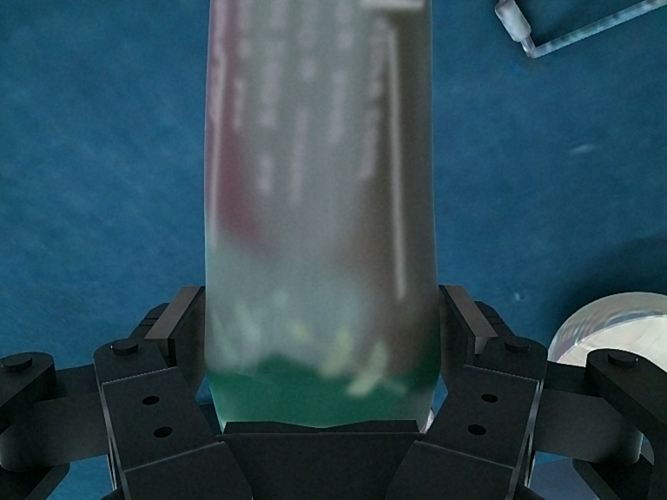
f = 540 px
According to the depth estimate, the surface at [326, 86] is 121 millimetres from the camera.
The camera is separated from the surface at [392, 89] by 126 millimetres.
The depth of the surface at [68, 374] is 109 millimetres.
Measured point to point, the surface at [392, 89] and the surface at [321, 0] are 26 millimetres apart.
